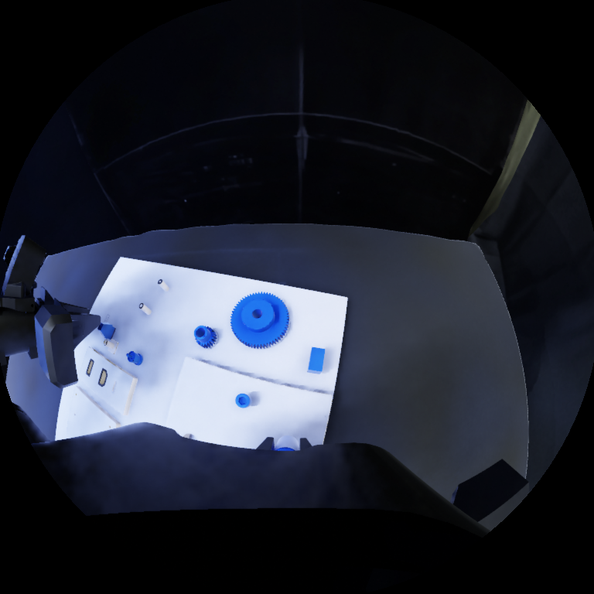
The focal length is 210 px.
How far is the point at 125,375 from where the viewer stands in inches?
6.91

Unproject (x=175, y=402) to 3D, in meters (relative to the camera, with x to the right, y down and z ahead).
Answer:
(-0.119, 0.104, 0.164)

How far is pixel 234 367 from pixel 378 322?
0.166 m

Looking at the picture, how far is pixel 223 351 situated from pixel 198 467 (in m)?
0.207

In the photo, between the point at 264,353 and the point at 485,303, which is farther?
the point at 485,303

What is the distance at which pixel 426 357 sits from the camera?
20.6cm

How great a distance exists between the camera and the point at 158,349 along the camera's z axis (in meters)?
0.203

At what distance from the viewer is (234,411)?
0.164m

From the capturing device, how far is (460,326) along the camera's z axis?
8.79 inches

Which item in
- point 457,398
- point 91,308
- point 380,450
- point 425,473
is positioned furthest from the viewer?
point 91,308

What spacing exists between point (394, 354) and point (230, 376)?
17.3 centimetres

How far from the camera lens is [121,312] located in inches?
8.86

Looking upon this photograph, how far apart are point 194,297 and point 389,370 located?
0.794 feet

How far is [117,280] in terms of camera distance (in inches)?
9.93

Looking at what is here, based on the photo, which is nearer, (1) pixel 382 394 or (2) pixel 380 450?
(2) pixel 380 450

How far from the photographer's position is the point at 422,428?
166 mm

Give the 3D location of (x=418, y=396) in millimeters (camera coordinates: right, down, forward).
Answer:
(132, 109, 185)
